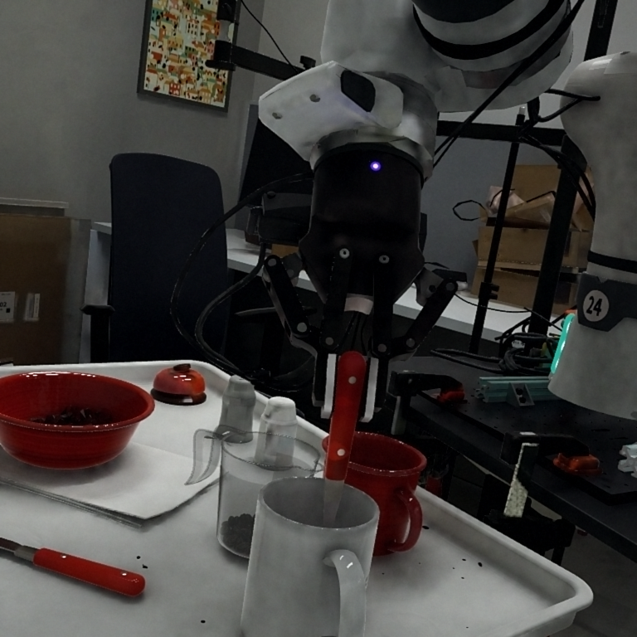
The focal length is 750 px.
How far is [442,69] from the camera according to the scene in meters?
0.515

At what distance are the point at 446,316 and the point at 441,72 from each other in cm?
145.4

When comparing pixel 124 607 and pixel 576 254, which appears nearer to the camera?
pixel 124 607

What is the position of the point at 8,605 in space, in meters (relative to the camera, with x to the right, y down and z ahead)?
(-0.205, 0.190, 0.498)

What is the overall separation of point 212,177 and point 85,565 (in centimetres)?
179.5

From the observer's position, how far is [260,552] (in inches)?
18.99

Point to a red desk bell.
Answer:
(181, 391)

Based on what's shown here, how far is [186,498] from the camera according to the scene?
2.232ft

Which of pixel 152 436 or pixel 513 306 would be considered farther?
pixel 513 306

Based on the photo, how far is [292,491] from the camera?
0.534m

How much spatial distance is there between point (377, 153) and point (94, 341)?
60.89 inches

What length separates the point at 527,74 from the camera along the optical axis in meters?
0.505

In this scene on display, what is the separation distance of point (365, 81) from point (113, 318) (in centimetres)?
160.8

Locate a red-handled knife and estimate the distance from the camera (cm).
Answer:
(63,561), 54.0 cm

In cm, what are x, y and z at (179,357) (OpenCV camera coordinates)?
(-41.5, 11.8, 224.6)

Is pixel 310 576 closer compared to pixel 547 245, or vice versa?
pixel 310 576

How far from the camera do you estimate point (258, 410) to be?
0.935 m

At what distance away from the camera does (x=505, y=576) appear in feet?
2.084

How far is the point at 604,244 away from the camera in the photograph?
0.814 m
